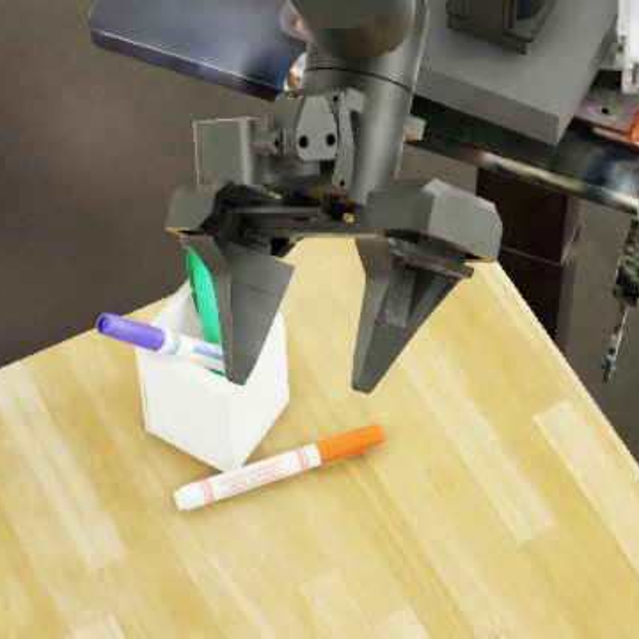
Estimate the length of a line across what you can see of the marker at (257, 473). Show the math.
Real size ≈ 9.4 cm
Endpoints: (175, 501), (319, 453)
Size in the image = √((319 − 175)² + (501 − 453)²) = 152 px
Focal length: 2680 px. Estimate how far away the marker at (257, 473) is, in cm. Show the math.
Distance = focal length × real size ÷ size in the image = 2680 × 9.4 ÷ 152 = 165.7 cm
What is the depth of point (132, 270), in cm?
270.4
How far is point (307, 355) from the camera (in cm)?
173.4
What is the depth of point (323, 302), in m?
1.758
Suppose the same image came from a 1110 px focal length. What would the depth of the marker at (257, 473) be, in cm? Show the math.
Distance = focal length × real size ÷ size in the image = 1110 × 9.4 ÷ 152 = 68.6 cm
